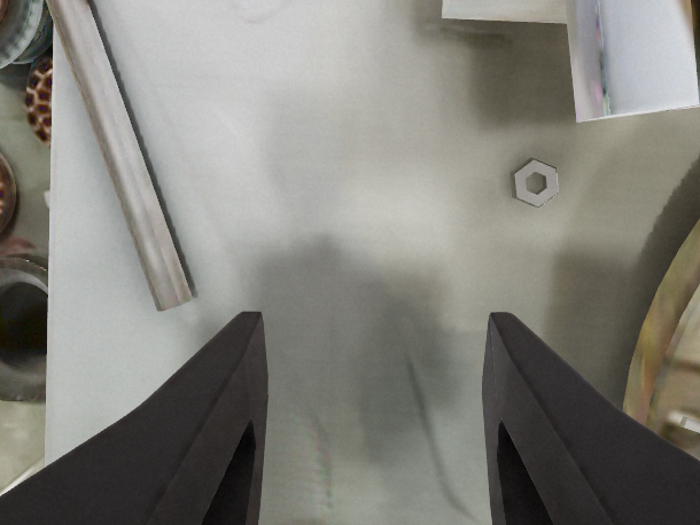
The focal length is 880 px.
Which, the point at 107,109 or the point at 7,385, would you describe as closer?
the point at 107,109

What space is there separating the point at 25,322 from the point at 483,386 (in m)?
0.974

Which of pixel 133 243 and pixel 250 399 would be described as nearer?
pixel 250 399

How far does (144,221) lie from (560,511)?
0.393ft

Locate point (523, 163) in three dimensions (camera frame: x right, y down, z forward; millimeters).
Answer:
(36, -20, 180)

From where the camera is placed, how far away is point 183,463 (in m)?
0.073

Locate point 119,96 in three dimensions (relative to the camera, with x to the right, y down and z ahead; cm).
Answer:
(-4.7, -3.4, 17.7)

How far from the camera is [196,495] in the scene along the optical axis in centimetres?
7.8

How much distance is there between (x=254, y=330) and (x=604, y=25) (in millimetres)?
68

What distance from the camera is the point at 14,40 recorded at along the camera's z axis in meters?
0.809

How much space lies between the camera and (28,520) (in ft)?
0.207

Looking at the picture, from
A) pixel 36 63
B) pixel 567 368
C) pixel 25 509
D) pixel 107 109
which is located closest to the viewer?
pixel 25 509

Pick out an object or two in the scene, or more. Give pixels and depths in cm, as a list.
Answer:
- nut [518,178]: 17.8 cm

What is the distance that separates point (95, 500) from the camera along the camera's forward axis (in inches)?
2.59

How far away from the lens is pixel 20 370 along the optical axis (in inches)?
39.68

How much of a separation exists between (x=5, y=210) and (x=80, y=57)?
34.41 inches

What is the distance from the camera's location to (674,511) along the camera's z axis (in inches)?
2.52

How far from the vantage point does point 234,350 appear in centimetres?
9.9
